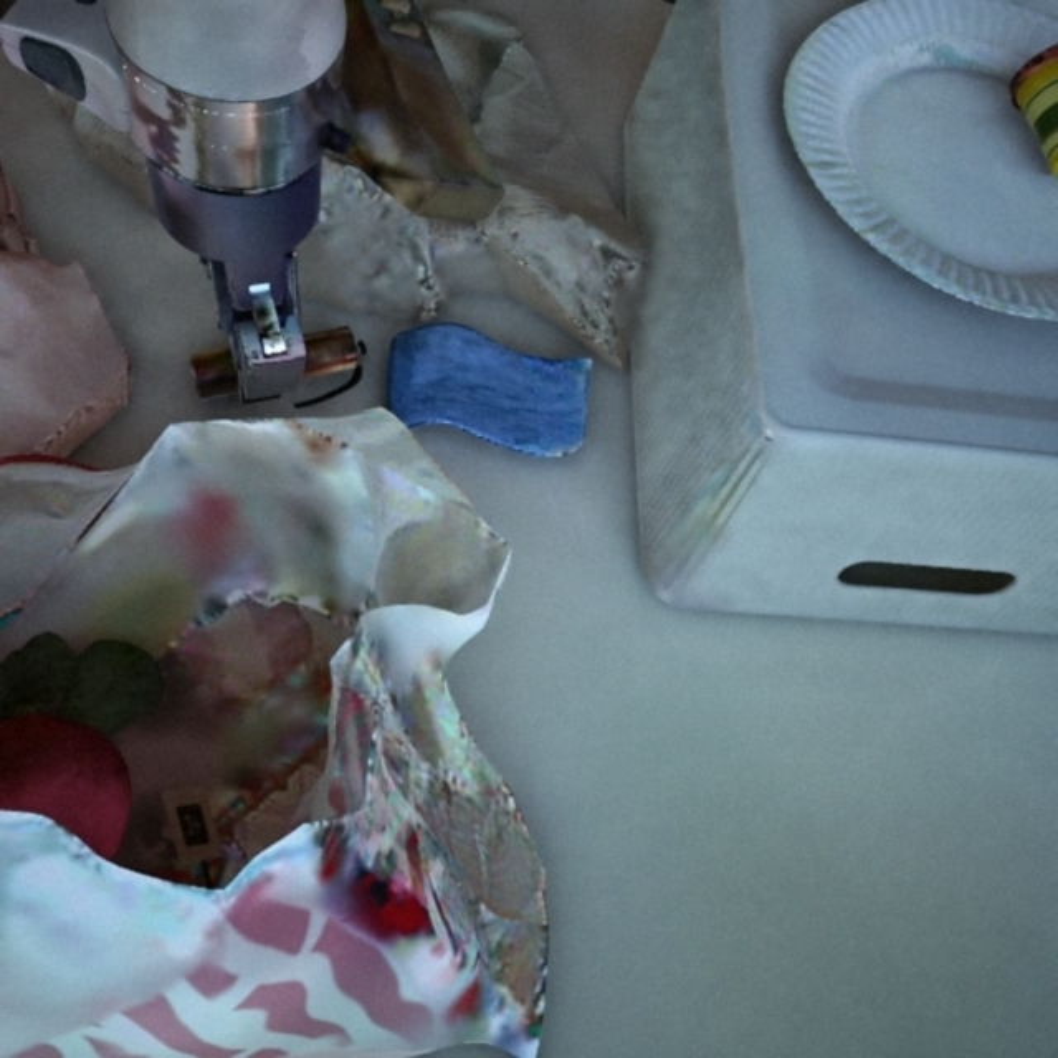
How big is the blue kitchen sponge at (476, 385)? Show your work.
Real size ≈ 11.6 cm
Endpoints: (388, 366), (586, 409)
Apparent size = √((586 - 388)² + (409 - 366)²) = 203 px
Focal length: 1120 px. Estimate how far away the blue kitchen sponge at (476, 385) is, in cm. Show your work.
Distance from the camera = focal length · real size / apparent size = 1120 · 11.6 / 203 = 64.0 cm
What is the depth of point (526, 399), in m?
0.641
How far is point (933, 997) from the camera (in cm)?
54.7
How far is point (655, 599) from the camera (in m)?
0.617
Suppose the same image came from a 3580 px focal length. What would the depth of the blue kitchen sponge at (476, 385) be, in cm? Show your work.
Distance from the camera = focal length · real size / apparent size = 3580 · 11.6 / 203 = 204.6 cm
